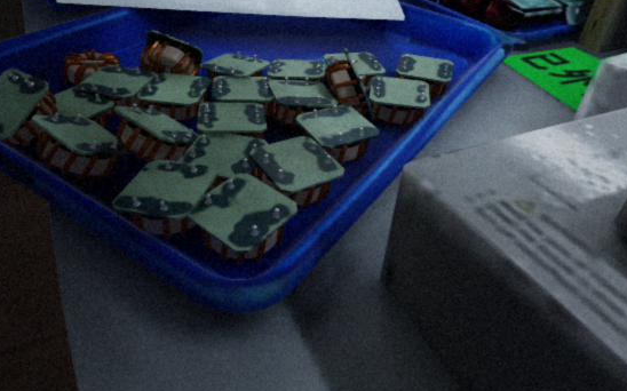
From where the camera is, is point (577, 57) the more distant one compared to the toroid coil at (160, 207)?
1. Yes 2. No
1.
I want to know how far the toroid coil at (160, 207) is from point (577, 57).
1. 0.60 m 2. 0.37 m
2.
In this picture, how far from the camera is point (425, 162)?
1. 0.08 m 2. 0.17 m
2.
